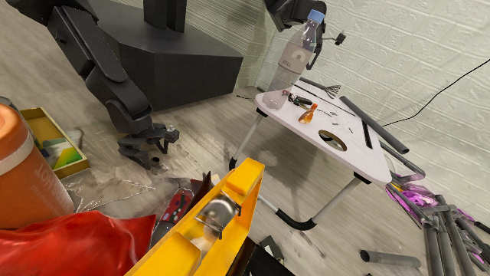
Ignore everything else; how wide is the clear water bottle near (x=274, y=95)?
Around 58mm, I'd say.
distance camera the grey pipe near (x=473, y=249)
The grey pipe near (x=473, y=249) sits about 647mm away.
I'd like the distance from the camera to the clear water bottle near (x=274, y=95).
Around 379mm.
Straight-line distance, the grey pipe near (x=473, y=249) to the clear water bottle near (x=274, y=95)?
~1100mm
